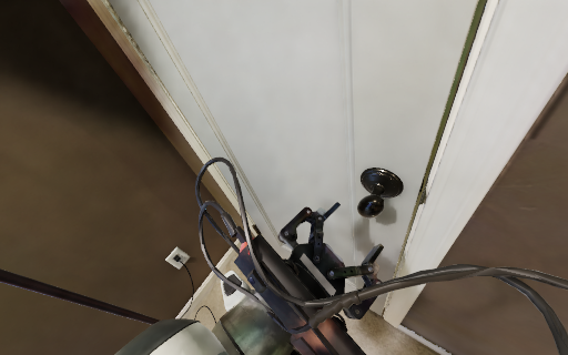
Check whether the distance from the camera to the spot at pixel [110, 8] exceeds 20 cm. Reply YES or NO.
YES
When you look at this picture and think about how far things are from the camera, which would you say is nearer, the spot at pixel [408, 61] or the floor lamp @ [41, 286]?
spot at pixel [408, 61]
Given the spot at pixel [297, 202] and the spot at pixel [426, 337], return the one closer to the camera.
spot at pixel [297, 202]
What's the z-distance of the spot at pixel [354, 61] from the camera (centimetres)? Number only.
25.7
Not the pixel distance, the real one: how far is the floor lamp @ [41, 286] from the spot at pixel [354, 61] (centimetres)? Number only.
66.1
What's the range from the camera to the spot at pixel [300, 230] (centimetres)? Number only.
79.4
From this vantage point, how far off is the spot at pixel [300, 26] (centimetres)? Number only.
27.4
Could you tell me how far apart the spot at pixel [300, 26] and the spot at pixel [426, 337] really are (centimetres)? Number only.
109.4
